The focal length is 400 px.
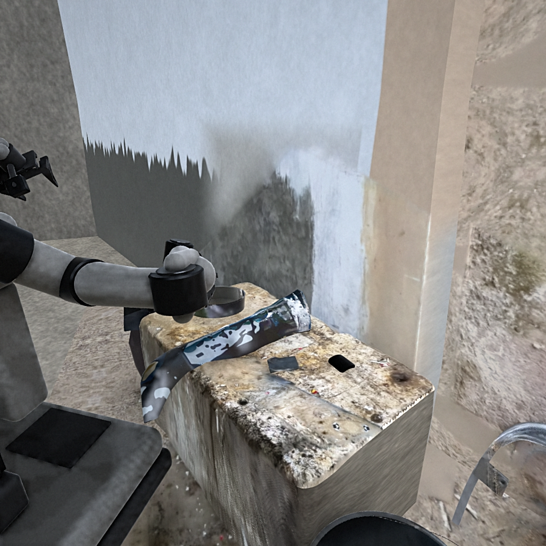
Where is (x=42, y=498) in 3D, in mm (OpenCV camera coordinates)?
(-496, 485, 850)

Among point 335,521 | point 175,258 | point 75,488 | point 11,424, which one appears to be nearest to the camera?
point 175,258

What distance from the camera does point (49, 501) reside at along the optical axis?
0.84 m

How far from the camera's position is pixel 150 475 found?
100.0 centimetres

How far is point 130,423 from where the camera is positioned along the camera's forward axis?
3.453 feet

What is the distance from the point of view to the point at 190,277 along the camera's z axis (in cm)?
60.4

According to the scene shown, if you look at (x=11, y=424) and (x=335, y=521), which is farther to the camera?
(x=11, y=424)

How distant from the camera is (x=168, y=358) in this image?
886 millimetres

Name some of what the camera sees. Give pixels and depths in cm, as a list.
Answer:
- curved grey metal band (538, 436): 90.4 cm
- dark blue-grey flat plate (288, 364): 95.2 cm
- curved camouflage shell (248, 340): 100.8 cm

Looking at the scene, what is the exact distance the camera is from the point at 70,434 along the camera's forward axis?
3.291ft

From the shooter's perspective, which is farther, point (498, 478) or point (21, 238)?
point (498, 478)

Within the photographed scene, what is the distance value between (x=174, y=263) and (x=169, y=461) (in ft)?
2.31

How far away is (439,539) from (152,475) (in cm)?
67.4

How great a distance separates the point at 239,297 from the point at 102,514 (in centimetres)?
64.3

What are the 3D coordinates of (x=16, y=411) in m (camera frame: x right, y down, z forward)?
(-0.508, 0.274, 0.782)

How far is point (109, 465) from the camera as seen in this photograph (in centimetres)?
92.3

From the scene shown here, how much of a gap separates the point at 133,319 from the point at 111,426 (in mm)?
510

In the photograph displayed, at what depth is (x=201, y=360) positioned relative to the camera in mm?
921
